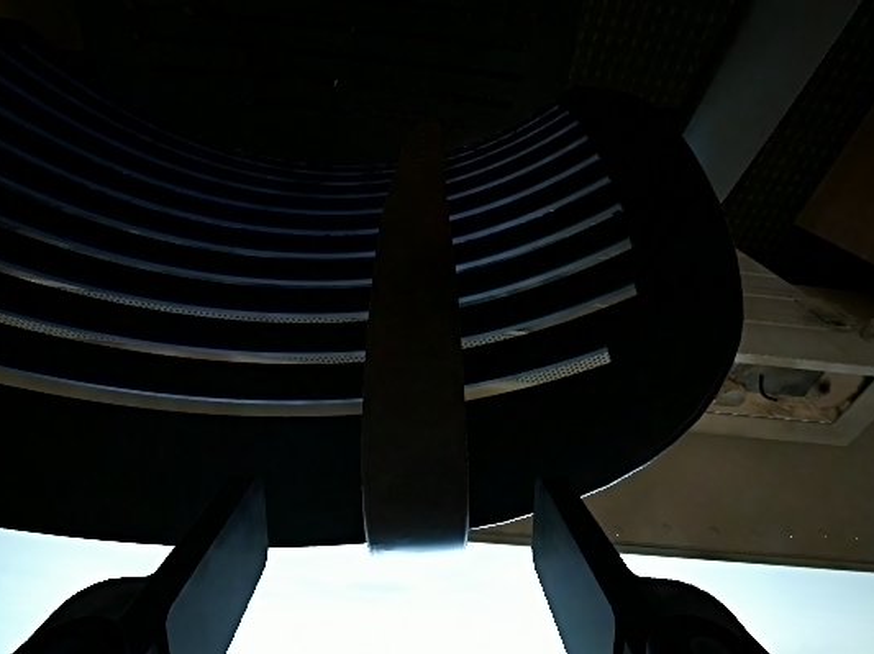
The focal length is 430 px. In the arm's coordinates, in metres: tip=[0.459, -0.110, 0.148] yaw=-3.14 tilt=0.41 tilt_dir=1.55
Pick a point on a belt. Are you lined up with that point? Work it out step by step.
Belt: pixel (420, 467)
Spot straight below the gripper: (406, 290)
Error right in the image ≈ 0.006 m
Error up in the image ≈ -0.035 m
Image right, in the arm's axes = (cos(yaw), sin(yaw)) = (cos(-3.14), sin(-3.14)) = (-1.000, -0.002)
Image up, in the arm's axes = (-sin(yaw), cos(yaw)) = (0.002, -1.000)
Move = error right · image right + error up · image up = 0.006 · (-1.000, -0.002) + (-0.035) · (0.002, -1.000) = (-0.006, 0.035) m
Target = tip + move = (0.459, -0.110) + (-0.006, 0.035) = (0.453, -0.075) m
Distance to move = √((-0.006)² + 0.035²) = 0.036 m
Lined up (within 0.02 m)? 0.036 ≥ 0.02, so no
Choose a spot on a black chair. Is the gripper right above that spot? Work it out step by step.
Black chair: pixel (169, 127)
Spot straight below the gripper: (406, 290)
Error right in the image ≈ -0.197 m
Error up in the image ≈ 0.027 m
Image right, in the arm's axes = (cos(yaw), sin(yaw)) = (cos(-3.14), sin(-3.14)) = (-1.000, -0.002)
Image up, in the arm's axes = (-sin(yaw), cos(yaw)) = (0.002, -1.000)
Move = error right · image right + error up · image up = -0.197 · (-1.000, -0.002) + 0.027 · (0.002, -1.000) = (0.197, -0.027) m
Target = tip + move = (0.459, -0.110) + (0.197, -0.027) = (0.656, -0.137) m
Distance to move = √(0.197² + (-0.027)²) = 0.199 m
Lined up (within 0.02 m)? 0.199 ≥ 0.02, so no
